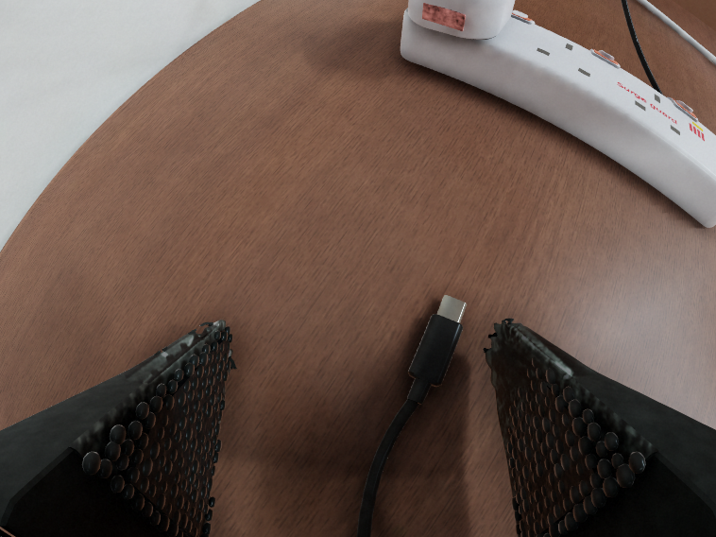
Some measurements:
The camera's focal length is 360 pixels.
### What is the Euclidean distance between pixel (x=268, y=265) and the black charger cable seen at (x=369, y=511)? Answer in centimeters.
That's roughly 8.9cm.

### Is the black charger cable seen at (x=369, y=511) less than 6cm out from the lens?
No

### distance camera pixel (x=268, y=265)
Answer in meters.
Roughly 0.128m from the viewpoint.

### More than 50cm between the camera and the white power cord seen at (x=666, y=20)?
No

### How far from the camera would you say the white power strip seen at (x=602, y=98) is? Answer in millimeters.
It's roughly 124mm from the lens.

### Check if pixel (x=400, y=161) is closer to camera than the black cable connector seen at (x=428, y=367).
No

